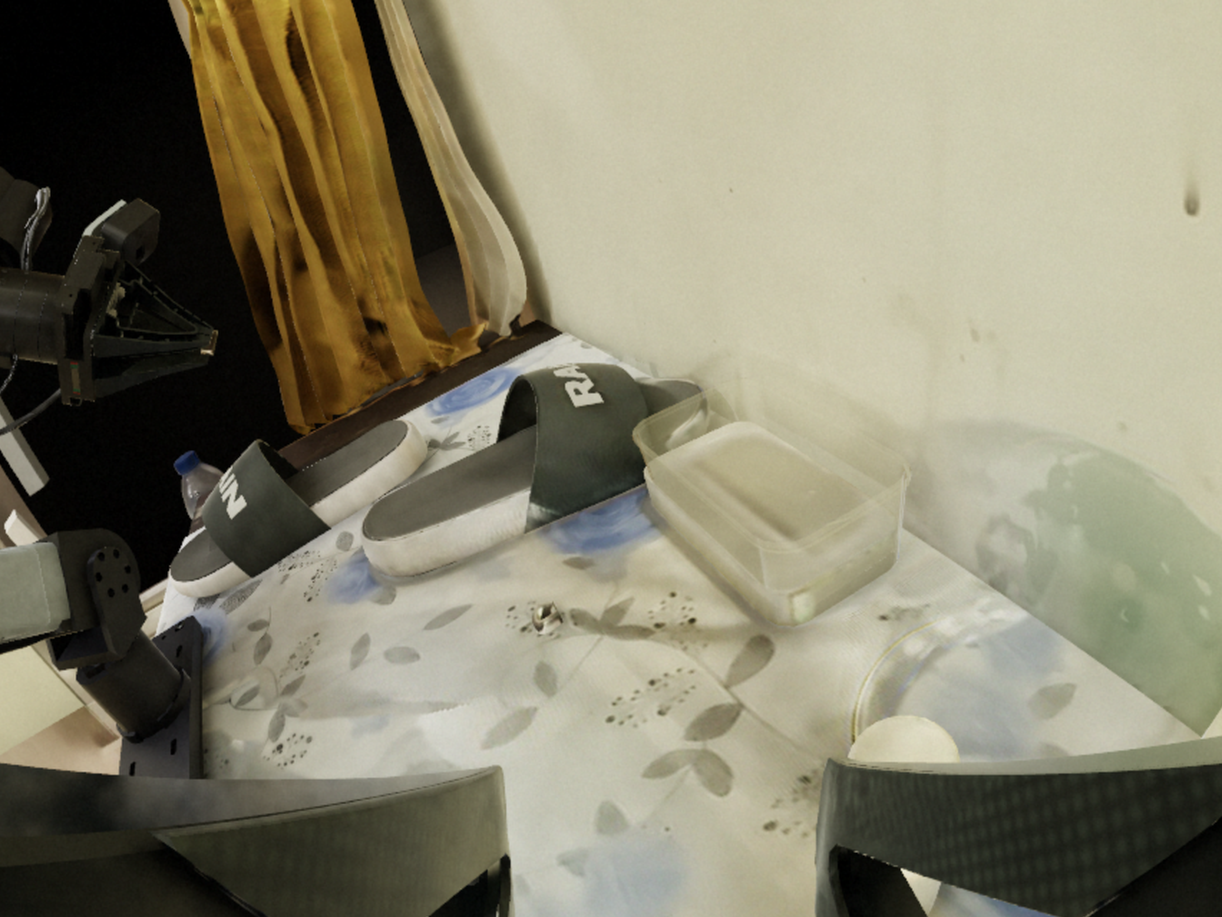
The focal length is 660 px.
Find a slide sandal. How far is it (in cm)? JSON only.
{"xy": [266, 492], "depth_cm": 52.2}
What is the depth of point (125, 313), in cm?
33.3
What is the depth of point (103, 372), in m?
0.33
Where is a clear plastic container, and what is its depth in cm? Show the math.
Location: (793, 475)
Opposite edges: (705, 556), (839, 421)
Span in pixels = sqrt((839 - 705)^2 + (556 - 421)^2) = 190 px
Real span ≈ 11.0 cm
Depth = focal length * real span / span in pixels = 660 * 11.0 / 190 = 38.2 cm
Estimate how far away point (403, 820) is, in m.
0.03
